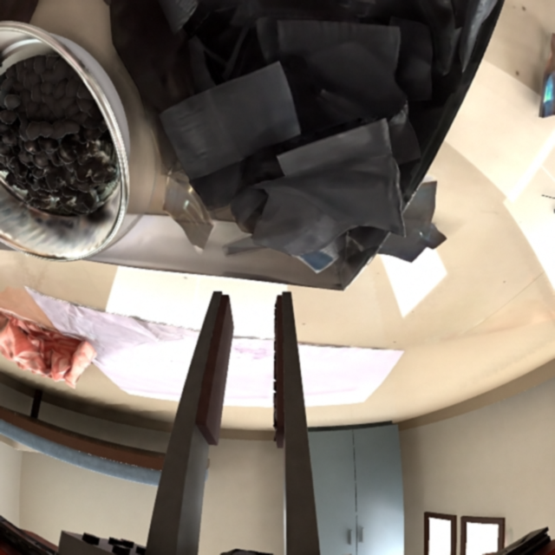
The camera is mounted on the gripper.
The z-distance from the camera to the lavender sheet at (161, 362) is twenty-three inches.
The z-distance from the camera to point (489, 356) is twenty-six inches.
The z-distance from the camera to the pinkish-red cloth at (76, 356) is nineteen inches.
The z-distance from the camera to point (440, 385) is thirty-six inches.
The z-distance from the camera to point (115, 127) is five inches.
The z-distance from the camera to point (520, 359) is thirty-one inches.
